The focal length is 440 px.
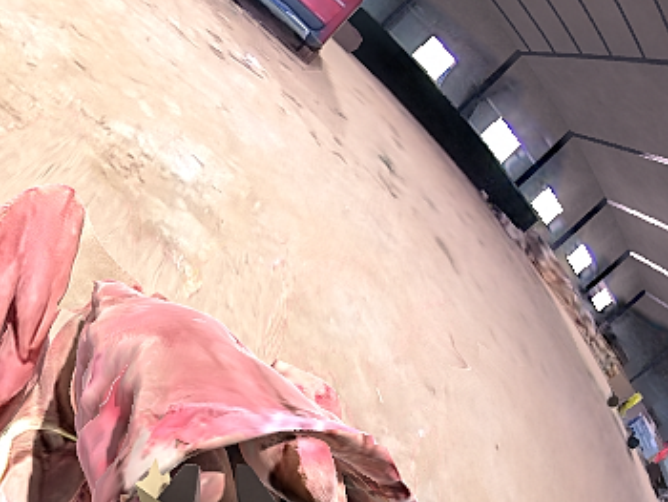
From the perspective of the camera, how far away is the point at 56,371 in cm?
39.5

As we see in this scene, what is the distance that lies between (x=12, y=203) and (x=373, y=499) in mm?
447

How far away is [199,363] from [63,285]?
32.0cm

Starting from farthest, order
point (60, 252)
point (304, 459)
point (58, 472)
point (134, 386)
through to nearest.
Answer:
point (60, 252)
point (58, 472)
point (134, 386)
point (304, 459)

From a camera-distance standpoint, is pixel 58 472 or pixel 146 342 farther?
pixel 58 472

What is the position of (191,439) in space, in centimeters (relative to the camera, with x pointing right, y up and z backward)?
(-3.7, -5.5, -11.5)

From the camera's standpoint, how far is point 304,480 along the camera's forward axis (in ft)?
0.40

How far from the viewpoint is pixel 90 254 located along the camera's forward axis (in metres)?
0.46

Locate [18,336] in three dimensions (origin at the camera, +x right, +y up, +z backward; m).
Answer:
(-0.269, -0.089, -0.316)

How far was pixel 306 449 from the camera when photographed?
131mm

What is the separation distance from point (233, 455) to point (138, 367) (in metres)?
0.05

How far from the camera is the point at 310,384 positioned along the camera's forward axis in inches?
20.21

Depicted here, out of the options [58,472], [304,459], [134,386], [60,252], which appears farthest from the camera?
[60,252]

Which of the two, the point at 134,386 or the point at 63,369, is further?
the point at 63,369

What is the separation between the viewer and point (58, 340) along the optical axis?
16.45 inches

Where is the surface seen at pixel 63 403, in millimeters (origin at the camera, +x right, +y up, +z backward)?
(-254, -166, -367)

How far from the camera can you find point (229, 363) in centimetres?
16.8

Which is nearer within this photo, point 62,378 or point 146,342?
point 146,342

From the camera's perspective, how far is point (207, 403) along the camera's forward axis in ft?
0.43

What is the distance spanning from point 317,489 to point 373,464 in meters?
0.04

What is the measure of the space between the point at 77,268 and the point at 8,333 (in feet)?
0.42

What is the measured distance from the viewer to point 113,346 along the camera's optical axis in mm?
200

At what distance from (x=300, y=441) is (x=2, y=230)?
37.3 centimetres
